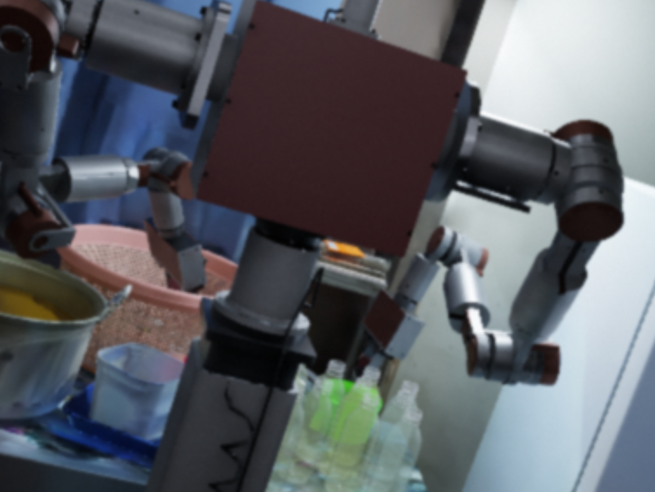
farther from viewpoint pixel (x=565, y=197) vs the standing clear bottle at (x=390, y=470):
The standing clear bottle at (x=390, y=470).
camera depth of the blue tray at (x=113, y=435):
1.75 m.
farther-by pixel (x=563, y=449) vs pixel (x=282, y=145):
0.51 m.
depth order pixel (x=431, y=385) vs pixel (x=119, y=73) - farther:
Pixel (x=431, y=385).
